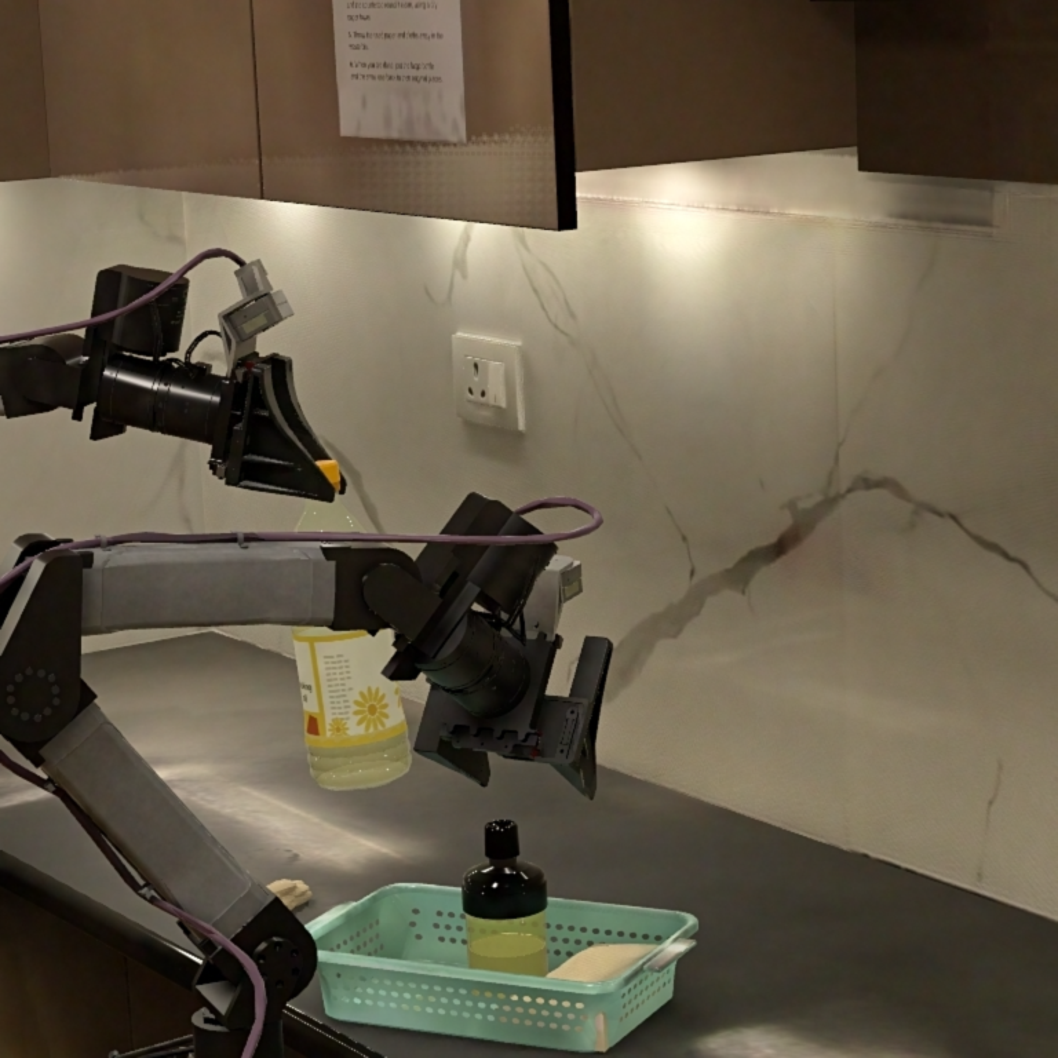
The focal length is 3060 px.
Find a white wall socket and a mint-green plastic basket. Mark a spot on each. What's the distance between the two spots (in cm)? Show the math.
White wall socket: pixel (480, 371), depth ≈ 307.0 cm
Mint-green plastic basket: pixel (436, 989), depth ≈ 237.1 cm
Offset in the image plane ≈ 51.6 cm
Depth offset = 307.0 - 237.1 = 69.9 cm
Straight-line distance = √(offset in the image plane² + depth offset²) = √(51.6² + 69.9²) = 86.9 cm
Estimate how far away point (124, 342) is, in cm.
247.0
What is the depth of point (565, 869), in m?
2.67
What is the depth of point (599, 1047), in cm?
222.6
